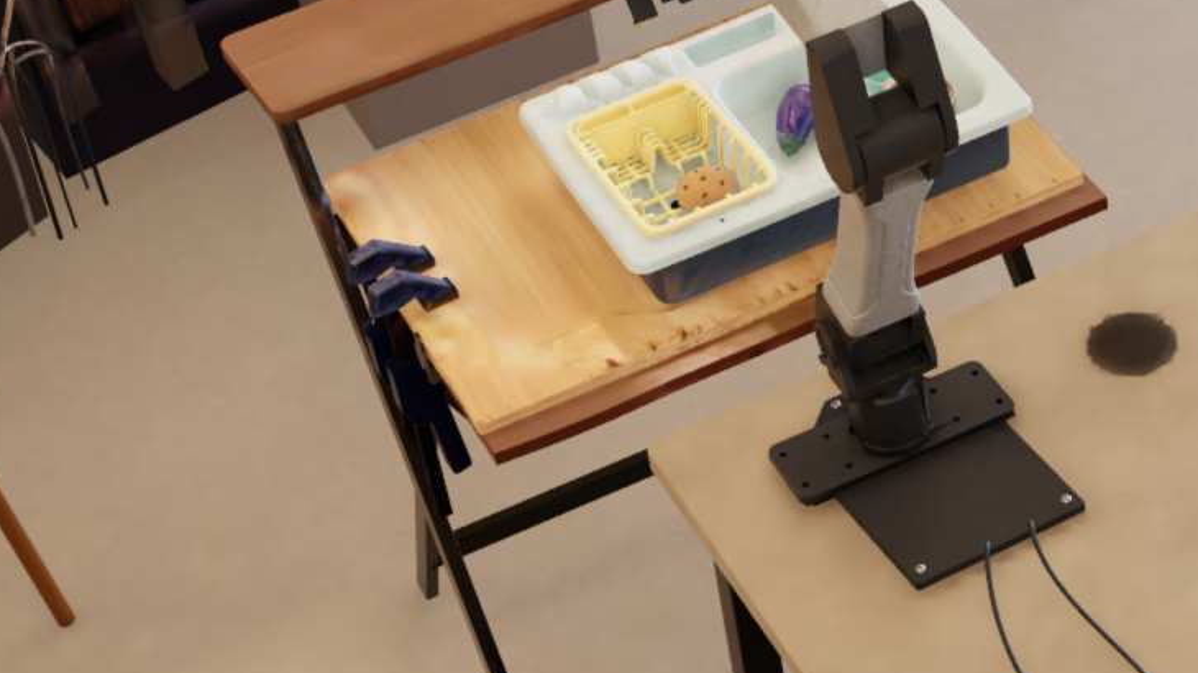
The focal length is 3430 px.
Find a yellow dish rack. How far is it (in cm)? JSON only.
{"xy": [614, 143], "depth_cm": 306.2}
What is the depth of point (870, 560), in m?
2.744
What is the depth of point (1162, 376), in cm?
285.1
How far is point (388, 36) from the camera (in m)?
3.195
